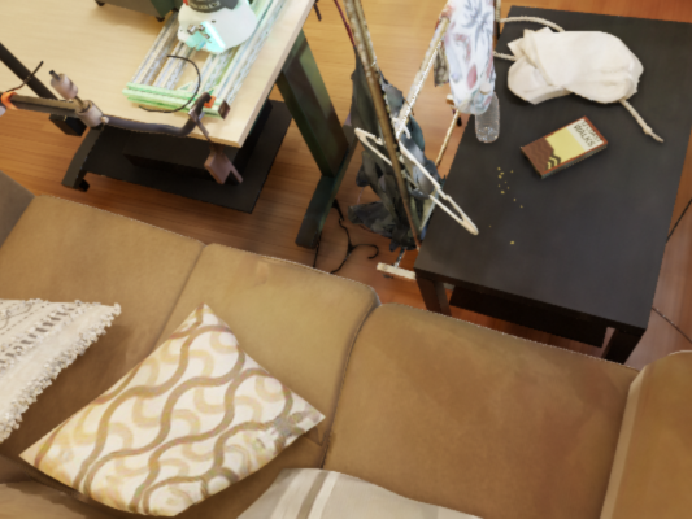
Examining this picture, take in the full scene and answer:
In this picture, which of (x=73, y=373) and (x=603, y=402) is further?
(x=73, y=373)

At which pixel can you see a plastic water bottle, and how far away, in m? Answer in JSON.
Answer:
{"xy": [483, 109], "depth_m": 1.461}

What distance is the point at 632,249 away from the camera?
1376mm

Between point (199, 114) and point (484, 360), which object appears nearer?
point (484, 360)

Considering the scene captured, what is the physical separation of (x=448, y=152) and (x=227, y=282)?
38.89 inches

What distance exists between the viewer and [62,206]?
1.885 meters

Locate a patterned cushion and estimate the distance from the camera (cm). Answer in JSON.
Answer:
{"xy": [209, 427], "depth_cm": 128.9}

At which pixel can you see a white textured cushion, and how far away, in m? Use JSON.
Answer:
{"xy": [48, 337], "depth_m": 1.478}

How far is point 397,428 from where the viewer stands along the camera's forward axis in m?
1.326

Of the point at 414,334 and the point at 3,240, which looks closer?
the point at 414,334

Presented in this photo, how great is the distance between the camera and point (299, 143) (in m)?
2.327

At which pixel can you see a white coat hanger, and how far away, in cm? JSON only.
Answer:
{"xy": [466, 222], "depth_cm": 127.1}

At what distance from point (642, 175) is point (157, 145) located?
1.649m

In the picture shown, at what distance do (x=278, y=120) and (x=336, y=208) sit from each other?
0.416 meters

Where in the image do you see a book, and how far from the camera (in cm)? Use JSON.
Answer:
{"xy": [558, 148], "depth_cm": 151.0}

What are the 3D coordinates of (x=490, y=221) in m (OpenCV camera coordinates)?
(0.370, -0.098, 1.495)

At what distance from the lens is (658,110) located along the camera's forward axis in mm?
1509

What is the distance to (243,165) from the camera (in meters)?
2.159

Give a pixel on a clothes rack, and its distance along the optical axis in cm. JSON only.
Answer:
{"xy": [368, 56], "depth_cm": 93.9}

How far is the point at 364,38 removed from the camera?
2.971 feet

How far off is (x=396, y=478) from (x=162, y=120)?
1.072 m

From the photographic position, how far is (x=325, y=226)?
2.140 m

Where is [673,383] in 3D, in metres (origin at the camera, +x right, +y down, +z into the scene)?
(0.568, 0.215, 1.005)
